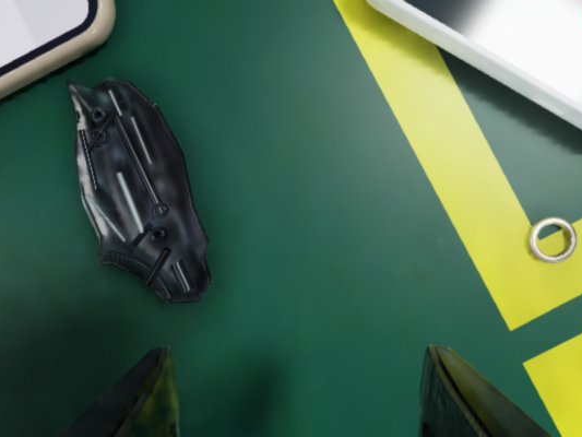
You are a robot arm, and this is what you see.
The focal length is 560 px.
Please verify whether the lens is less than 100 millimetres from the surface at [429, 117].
No.

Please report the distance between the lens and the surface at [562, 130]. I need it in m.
Roughly 0.173 metres.

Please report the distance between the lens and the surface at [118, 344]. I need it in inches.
Roughly 7.1 inches.

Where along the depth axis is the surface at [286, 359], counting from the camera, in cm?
Roughly 17.9 centimetres.

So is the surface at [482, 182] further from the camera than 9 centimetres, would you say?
Yes.

